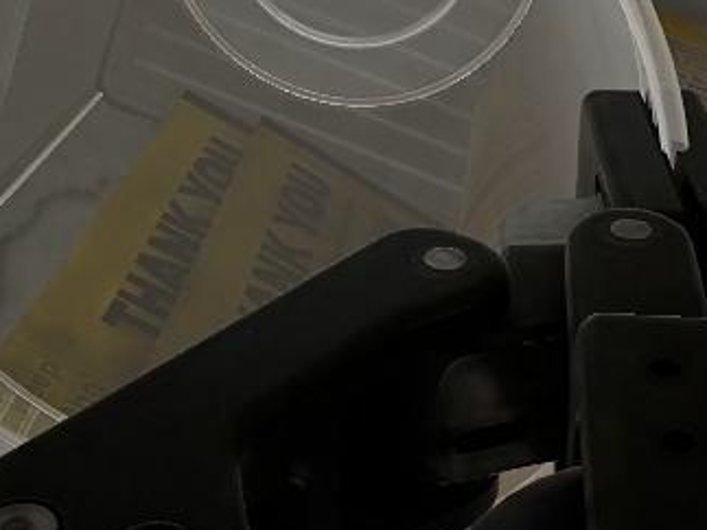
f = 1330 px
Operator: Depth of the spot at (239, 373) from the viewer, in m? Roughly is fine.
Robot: Maybe 0.11 metres.
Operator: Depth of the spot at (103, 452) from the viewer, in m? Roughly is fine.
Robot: Maybe 0.10 metres.
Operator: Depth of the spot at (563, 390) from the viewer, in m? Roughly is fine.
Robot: Maybe 0.12 metres.
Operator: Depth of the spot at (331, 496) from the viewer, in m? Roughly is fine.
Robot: Maybe 0.11 metres.
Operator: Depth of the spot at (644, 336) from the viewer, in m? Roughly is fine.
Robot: Maybe 0.10 metres.
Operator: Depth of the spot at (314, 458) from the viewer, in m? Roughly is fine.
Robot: Maybe 0.11 metres.
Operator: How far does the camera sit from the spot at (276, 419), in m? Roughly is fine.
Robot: Roughly 0.10 metres from the viewpoint.
